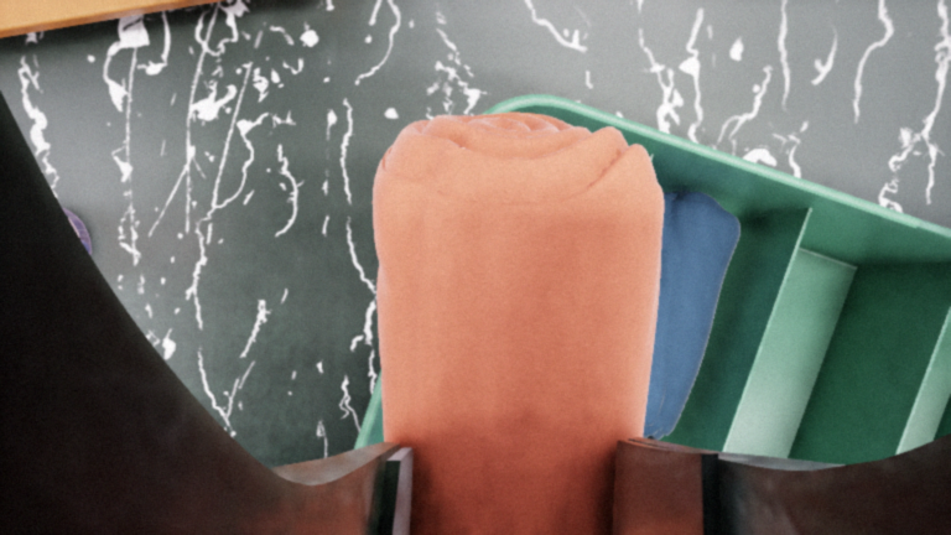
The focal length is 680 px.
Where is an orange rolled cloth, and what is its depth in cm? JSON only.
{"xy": [531, 292], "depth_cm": 9.4}
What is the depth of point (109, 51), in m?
0.305
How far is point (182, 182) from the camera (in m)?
0.307
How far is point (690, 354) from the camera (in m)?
0.255
